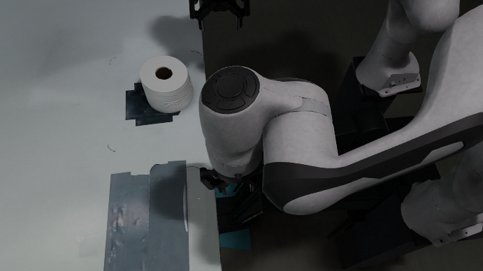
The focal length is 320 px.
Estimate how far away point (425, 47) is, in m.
2.123
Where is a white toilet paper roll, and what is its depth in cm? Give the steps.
Pixel: (170, 97)
Opposite edges: (157, 55), (176, 111)
Apparent size = √((176 − 157)² + (111 − 55)²) = 59 px
Real size ≈ 16.6 cm
Distance from the camera = focal length × real size ÷ apparent size = 320 × 16.6 ÷ 59 = 90.0 cm
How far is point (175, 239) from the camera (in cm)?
80.2
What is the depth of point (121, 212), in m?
0.827
